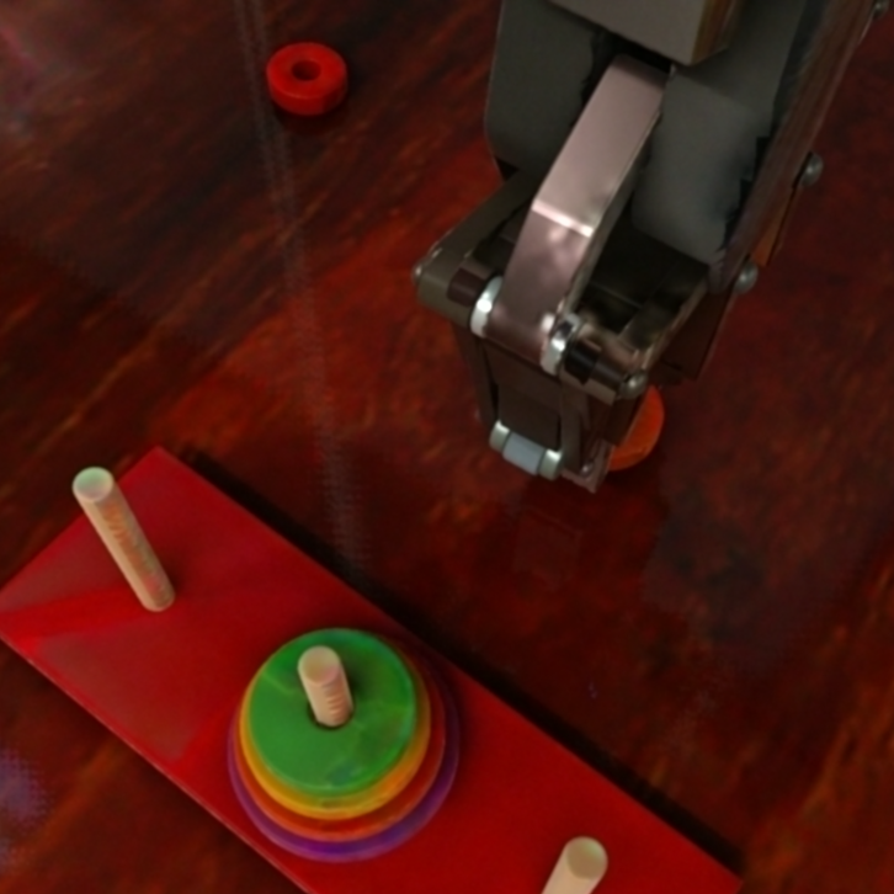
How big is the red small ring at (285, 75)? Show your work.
True size ≈ 2.5 cm
Edge pixels: (269, 85), (345, 72)
Size in the image = √((345 − 269)² + (85 − 72)²) = 77 px
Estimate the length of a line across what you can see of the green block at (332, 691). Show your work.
True size ≈ 3.5 cm
Edge pixels: (332, 629), (332, 797)
Size in the image = 797 − 629 = 168 px
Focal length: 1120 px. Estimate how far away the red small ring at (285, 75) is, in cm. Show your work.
Depth = focal length × true size / size in the image = 1120 × 2.5 / 77 = 36.4 cm
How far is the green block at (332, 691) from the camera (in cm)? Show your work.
Depth = focal length × true size / size in the image = 1120 × 3.5 / 168 = 23.3 cm
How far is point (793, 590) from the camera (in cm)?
30.1
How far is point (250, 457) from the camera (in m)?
0.31
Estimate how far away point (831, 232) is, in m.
0.36
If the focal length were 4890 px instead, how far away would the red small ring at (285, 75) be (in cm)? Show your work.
Depth = focal length × true size / size in the image = 4890 × 2.5 / 77 = 158.8 cm
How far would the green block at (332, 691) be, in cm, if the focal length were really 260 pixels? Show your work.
Depth = focal length × true size / size in the image = 260 × 3.5 / 168 = 5.4 cm
